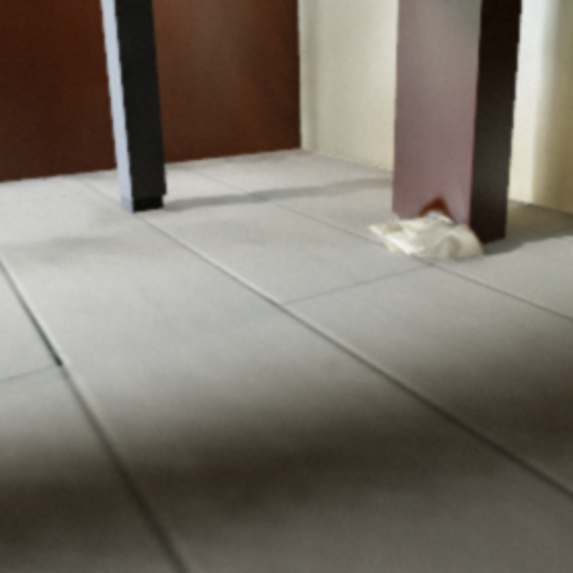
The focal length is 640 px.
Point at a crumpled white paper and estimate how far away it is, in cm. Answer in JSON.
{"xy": [432, 231], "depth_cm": 60.0}
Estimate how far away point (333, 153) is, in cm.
109.1
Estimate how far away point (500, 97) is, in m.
0.587
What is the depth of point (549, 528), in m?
0.259
